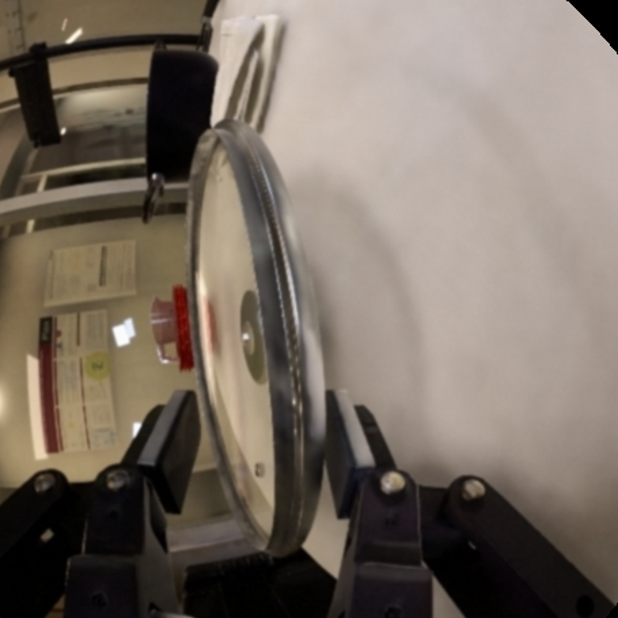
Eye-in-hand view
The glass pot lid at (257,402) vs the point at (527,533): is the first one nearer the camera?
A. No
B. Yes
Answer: A.
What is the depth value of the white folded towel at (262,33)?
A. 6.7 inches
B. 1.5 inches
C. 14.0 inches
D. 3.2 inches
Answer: A.
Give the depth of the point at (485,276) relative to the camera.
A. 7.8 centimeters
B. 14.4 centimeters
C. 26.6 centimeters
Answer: A.
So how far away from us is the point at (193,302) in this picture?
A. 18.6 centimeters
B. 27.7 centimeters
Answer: B.
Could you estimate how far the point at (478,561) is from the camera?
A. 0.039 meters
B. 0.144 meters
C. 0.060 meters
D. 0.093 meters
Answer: A.
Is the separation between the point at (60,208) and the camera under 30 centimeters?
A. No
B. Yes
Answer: A.
